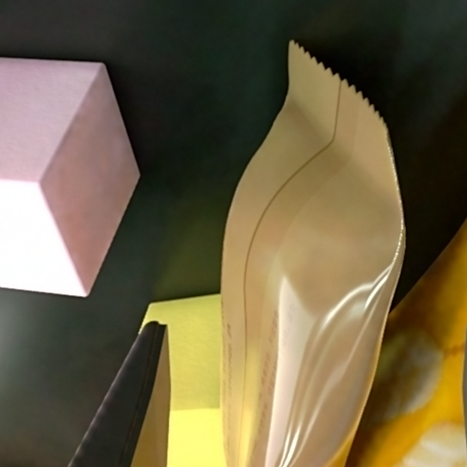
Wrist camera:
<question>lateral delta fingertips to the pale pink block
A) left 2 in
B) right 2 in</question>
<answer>A</answer>
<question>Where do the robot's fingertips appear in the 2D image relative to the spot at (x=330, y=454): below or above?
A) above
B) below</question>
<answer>A</answer>
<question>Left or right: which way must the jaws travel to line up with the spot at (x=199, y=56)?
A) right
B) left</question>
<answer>B</answer>
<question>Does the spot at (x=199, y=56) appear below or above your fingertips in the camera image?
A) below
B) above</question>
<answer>B</answer>
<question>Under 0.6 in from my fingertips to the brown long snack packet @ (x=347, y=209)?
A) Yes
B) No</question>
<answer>B</answer>
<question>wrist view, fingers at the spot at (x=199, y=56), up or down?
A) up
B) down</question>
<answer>A</answer>
